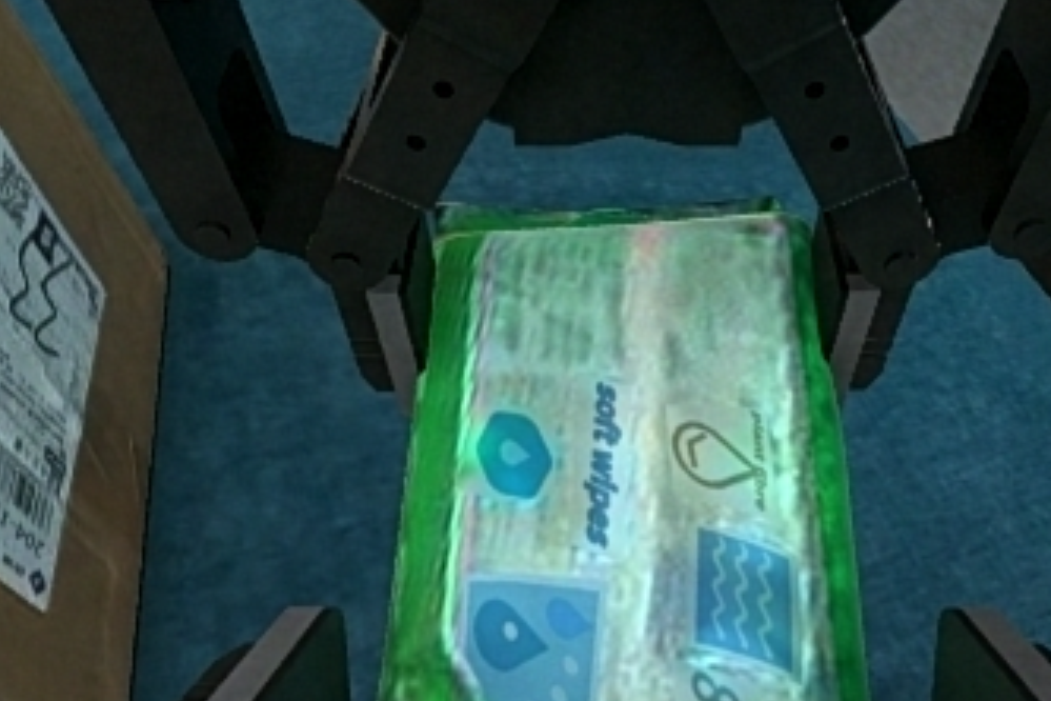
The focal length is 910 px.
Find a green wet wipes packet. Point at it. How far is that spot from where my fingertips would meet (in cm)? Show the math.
Where the fingertips would meet: pixel (640, 650), depth ≈ 13.8 cm
Green wet wipes packet: pixel (718, 664), depth ≈ 13.1 cm
Forward = object depth − fingertip depth = 13.1 − 13.8 = -0.7 cm
Right of the fingertips ≈ 1.1 cm
Down from the fingertips ≈ 0.1 cm
Straight-line distance = √(forward² + right² + down²) = √((-0.7)² + 1.1² + 0.1²) = 1.3 cm
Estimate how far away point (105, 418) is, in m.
0.33
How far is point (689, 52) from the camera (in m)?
0.11
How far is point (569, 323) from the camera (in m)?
0.16
